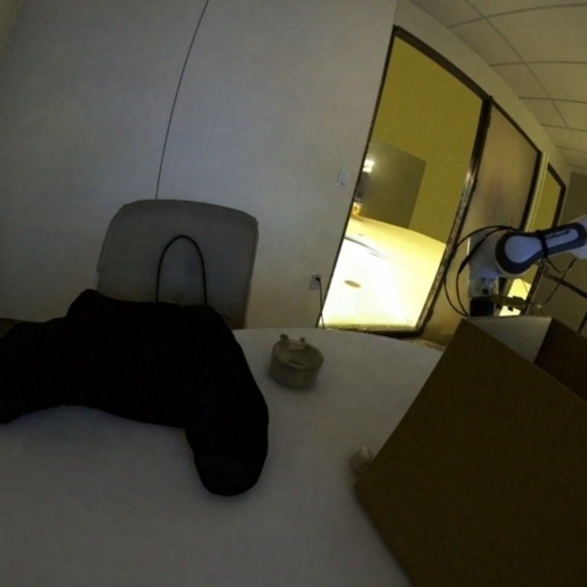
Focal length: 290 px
The distance of the black clothing at (x=56, y=363) from the point at (x=167, y=106) is about 150 cm.
In camera coordinates, the black clothing at (x=56, y=363) has a depth of 23 cm.
Depth comparison of the point at (x=131, y=533) and the point at (x=167, y=106): the farther is the point at (x=167, y=106).
Of the point at (x=391, y=355) and the point at (x=121, y=141), the more remote from the camera is the point at (x=121, y=141).
